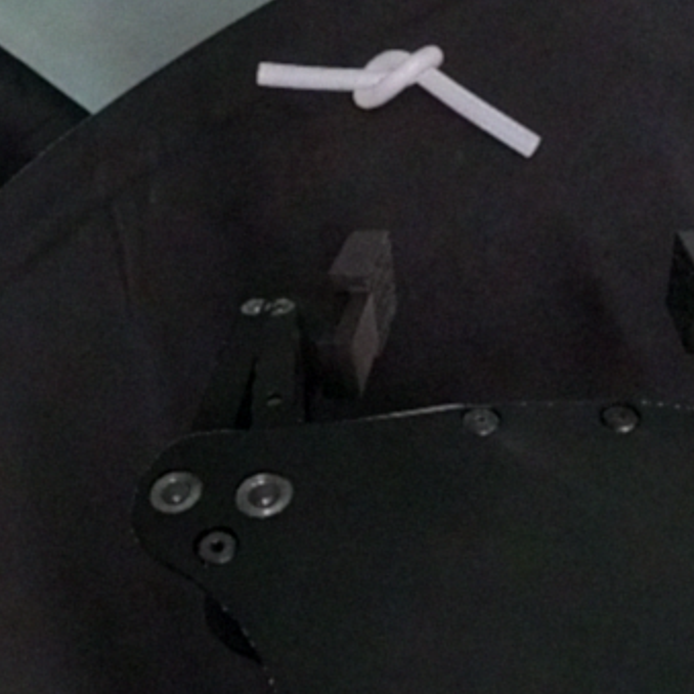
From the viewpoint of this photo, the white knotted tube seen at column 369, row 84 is 18.1 centimetres away.
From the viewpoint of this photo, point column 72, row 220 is 25.6 centimetres away.
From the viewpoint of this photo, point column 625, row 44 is 15.3 centimetres away.
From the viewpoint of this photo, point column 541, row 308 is 15.9 centimetres away.
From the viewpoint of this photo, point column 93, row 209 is 25.1 centimetres away.
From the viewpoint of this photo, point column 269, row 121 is 21.1 centimetres away.
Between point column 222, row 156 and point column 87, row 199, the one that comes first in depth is point column 222, row 156.
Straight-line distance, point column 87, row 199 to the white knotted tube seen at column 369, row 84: 15.6 centimetres.
